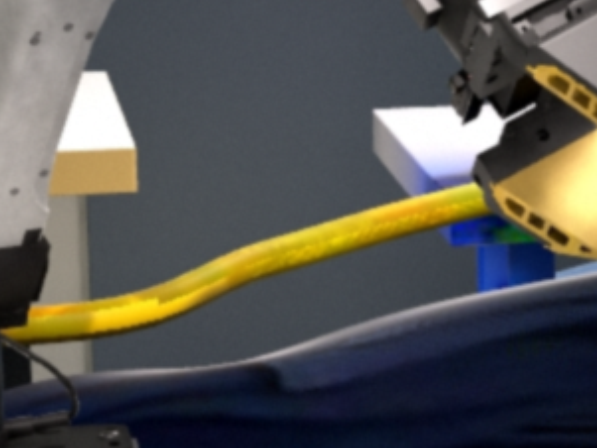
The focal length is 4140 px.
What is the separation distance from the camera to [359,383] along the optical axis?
266.8 centimetres

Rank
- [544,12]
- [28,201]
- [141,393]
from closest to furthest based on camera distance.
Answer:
[544,12]
[28,201]
[141,393]

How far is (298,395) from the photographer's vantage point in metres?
2.656

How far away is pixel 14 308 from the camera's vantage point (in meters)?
2.242

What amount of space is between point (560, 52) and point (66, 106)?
49.0 centimetres

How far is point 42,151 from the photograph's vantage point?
2.167 m

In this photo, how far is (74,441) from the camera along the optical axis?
2.274m

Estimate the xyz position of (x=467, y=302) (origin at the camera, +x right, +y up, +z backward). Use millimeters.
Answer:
(112, -52, -2765)

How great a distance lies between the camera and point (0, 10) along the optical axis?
6.946ft

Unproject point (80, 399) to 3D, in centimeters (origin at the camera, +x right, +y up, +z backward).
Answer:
(-13.9, -11.2, -263.1)

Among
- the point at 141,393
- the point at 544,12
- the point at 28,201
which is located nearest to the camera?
the point at 544,12

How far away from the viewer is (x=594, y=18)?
173.1 centimetres

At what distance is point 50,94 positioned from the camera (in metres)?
2.139

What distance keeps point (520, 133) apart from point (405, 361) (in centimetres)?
84.8

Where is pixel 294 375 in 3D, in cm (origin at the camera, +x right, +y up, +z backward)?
(-0.3, -9.8, -267.5)

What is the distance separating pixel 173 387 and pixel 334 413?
104 mm

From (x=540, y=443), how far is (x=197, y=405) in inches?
8.62

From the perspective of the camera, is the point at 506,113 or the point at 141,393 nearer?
the point at 506,113

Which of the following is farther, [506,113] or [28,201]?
[28,201]

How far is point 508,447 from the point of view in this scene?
8.522ft

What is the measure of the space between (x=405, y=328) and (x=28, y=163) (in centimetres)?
60.9
